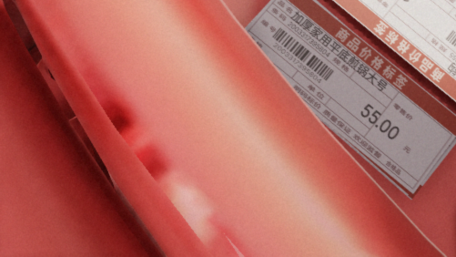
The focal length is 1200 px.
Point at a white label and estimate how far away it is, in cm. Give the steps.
Pixel: (349, 103)
Endpoints: (260, 12), (439, 158)
Size in the image = sqrt((439 - 260)^2 + (158 - 12)^2) = 231 px
True size: about 9.3 cm
Depth = focal length * true size / size in the image = 1200 * 9.3 / 231 = 48.3 cm
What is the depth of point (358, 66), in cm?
48.8
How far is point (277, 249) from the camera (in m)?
0.18
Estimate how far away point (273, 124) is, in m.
0.19
